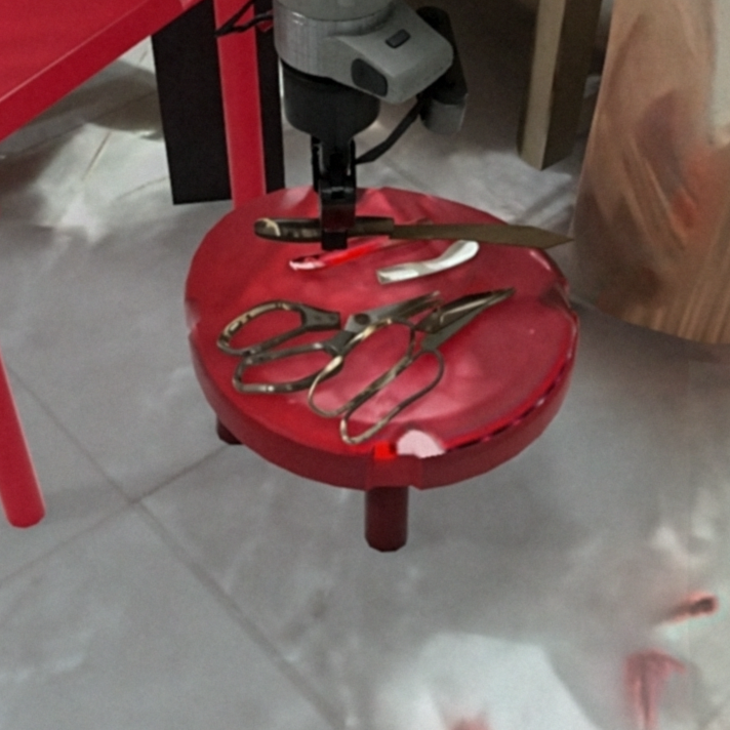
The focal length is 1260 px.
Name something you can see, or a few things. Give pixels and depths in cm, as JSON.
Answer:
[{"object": "black handled knife", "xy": [479, 232], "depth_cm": 106.5}, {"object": "scissors", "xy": [322, 321], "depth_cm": 107.0}, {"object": "metal shears", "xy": [434, 327], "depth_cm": 105.8}]

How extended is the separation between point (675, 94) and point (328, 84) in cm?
36.3

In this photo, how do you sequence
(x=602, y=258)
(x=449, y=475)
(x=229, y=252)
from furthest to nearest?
1. (x=602, y=258)
2. (x=229, y=252)
3. (x=449, y=475)

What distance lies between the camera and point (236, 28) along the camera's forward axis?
100.2 centimetres

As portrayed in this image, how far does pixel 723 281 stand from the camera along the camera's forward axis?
4.012ft

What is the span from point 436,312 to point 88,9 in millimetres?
373

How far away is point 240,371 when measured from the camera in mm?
1024

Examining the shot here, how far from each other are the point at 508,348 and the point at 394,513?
0.561 ft

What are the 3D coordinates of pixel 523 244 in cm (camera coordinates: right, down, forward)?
(13.3, -10.1, 105.7)

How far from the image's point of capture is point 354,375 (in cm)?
104.0

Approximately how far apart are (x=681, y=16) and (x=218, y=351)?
1.595 feet

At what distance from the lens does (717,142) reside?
1.101 m

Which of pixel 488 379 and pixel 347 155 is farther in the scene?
pixel 488 379

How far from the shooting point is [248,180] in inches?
49.38

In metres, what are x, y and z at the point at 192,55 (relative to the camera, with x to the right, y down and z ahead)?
(-0.179, -0.321, 1.302)

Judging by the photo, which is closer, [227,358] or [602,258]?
[227,358]

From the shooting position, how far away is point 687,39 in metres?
1.077

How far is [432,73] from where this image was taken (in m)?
0.878
